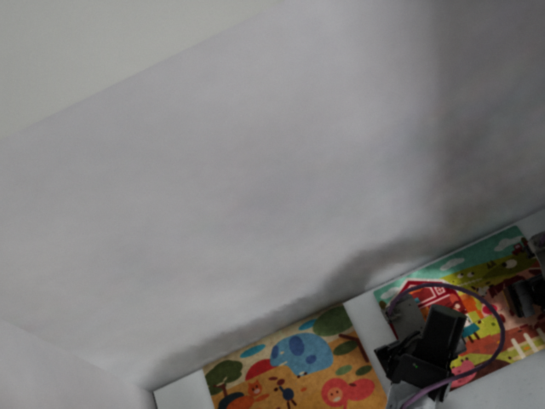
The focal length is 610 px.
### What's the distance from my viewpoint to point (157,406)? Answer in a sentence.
The distance between the lens and point (157,406) is 120.9 cm.

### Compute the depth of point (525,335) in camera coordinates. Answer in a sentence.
Point (525,335) sits 108.8 cm from the camera.

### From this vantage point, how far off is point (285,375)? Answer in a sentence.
The camera is separated from point (285,375) by 116.8 cm.

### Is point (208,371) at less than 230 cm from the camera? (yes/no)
yes

